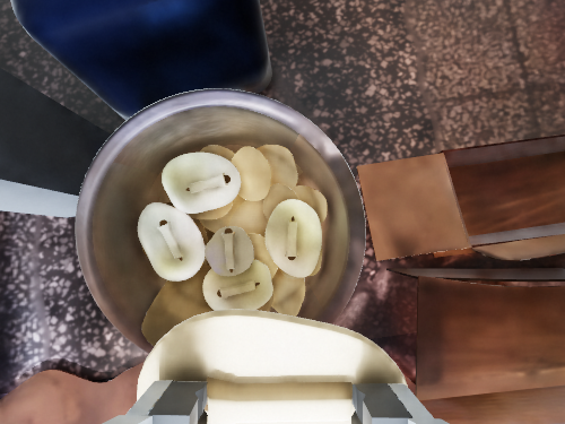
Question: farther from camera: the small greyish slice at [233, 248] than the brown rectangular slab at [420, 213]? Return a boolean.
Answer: false

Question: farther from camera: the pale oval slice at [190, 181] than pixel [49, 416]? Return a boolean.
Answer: false

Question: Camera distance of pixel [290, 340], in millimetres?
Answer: Roughly 74 mm from the viewpoint.

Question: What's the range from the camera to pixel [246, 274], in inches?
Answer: I'd say 12.2 in.

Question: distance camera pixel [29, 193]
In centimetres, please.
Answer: The camera is 37.5 cm from pixel [29, 193].

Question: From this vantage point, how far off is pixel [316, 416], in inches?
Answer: It's roughly 2.9 in from the lens.

